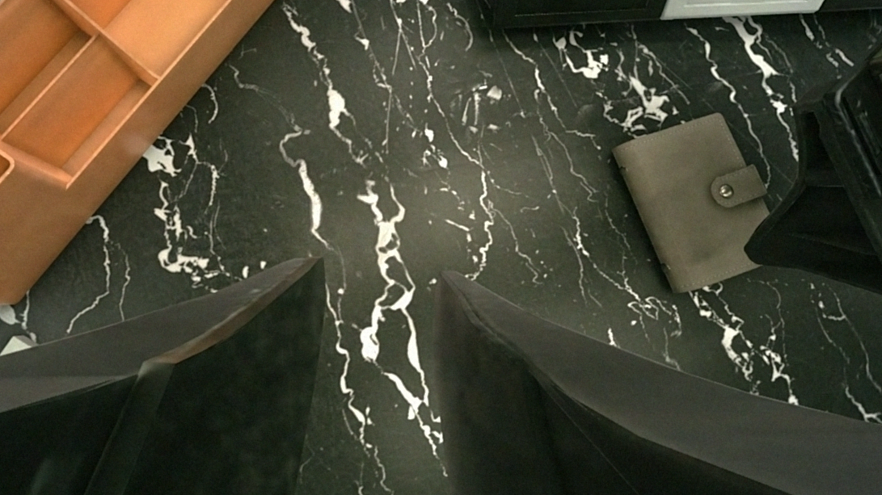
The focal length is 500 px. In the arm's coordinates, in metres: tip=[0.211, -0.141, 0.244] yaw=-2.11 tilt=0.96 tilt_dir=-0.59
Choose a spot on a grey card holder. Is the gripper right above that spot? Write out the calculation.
Grey card holder: at (708, 212)
Where the gripper would land: (359, 290)
Error right in the picture ≈ 0.230 m
Error up in the picture ≈ 0.052 m
Picture right, in the arm's axes = (cos(yaw), sin(yaw)) = (cos(-2.11), sin(-2.11)) = (-0.513, -0.858)
Picture up, in the arm's axes = (-sin(yaw), cos(yaw)) = (0.858, -0.513)
Move = error right * picture right + error up * picture up = 0.230 * (-0.513, -0.858) + 0.052 * (0.858, -0.513) = (-0.073, -0.224) m
Target = tip + move = (0.211, -0.141) + (-0.073, -0.224) = (0.138, -0.365) m
Distance to move = sqrt((-0.073)^2 + (-0.224)^2) = 0.236 m
Lined up (within 0.02 m)? 0.236 >= 0.02, so no
